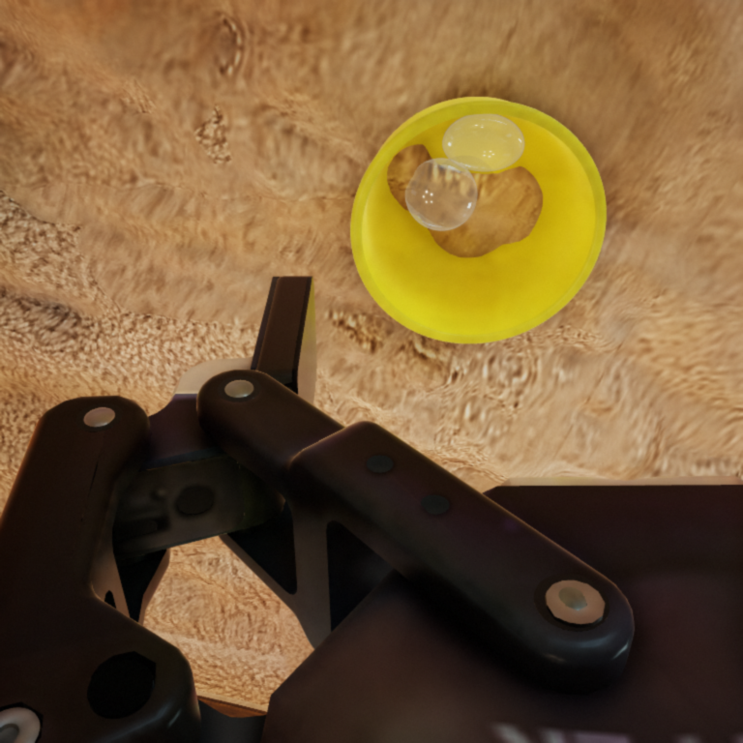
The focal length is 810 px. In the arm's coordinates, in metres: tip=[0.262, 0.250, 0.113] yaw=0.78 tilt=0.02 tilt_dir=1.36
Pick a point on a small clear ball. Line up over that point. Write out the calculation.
Small clear ball: pixel (438, 184)
Where the gripper would land: (486, 198)
Offset right in the image ≈ -0.013 m
Offset up in the image ≈ 0.006 m
Image right, in the arm's axes = (cos(yaw), sin(yaw)) = (cos(0.78), sin(0.78)) = (0.711, 0.703)
Image up, in the arm's axes = (-sin(yaw), cos(yaw)) = (-0.703, 0.711)
Move = offset right * image right + offset up * image up = -0.013 * (0.711, 0.703) + 0.006 * (-0.703, 0.711) = (-0.013, -0.005) m
Goal = tip + move = (0.262, 0.250) + (-0.013, -0.005) = (0.249, 0.245) m
Distance to move = sqrt((-0.013)^2 + (-0.005)^2) = 0.014 m
Lined up before the move (within 0.02 m)? 0.014 < 0.02, so yes
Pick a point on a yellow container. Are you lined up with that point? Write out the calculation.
Yellow container: pixel (507, 297)
Where the gripper would land: (486, 198)
Offset right in the image ≈ 0.005 m
Offset up in the image ≈ -0.022 m
Image right, in the arm's axes = (cos(yaw), sin(yaw)) = (cos(0.78), sin(0.78)) = (0.711, 0.703)
Image up, in the arm's axes = (-sin(yaw), cos(yaw)) = (-0.703, 0.711)
Move = offset right * image right + offset up * image up = 0.005 * (0.711, 0.703) + (-0.022) * (-0.703, 0.711) = (0.019, -0.012) m
Goal = tip + move = (0.262, 0.250) + (0.019, -0.012) = (0.281, 0.238) m
Distance to move = sqrt(0.019^2 + (-0.012)^2) = 0.022 m
Lined up (within 0.02 m)? 0.022 >= 0.02, so no
